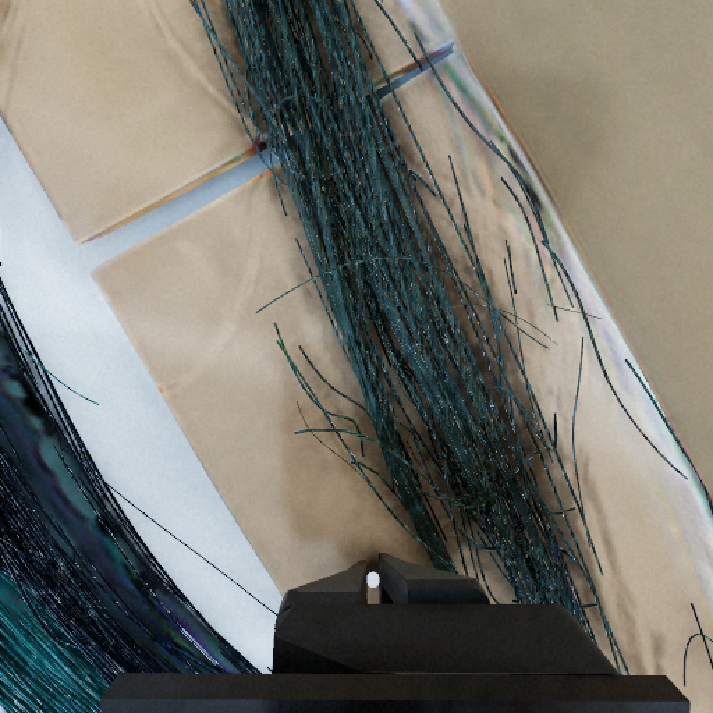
- Euclidean the spot at (x=288, y=348)–the spot at (x=206, y=231) (inches): 2.2
- the spot at (x=152, y=411) distance from lens (inches): 7.0
- point-to-point distance the spot at (x=525, y=195)–the spot at (x=152, y=411) (inches): 6.9
- the spot at (x=206, y=231) depth value (inches): 6.6
- the spot at (x=525, y=195) distance from lens (inches): 6.5
- depth reading for the spot at (x=288, y=348) (inches): 6.7
- range to the spot at (x=692, y=251) (inches): 4.7
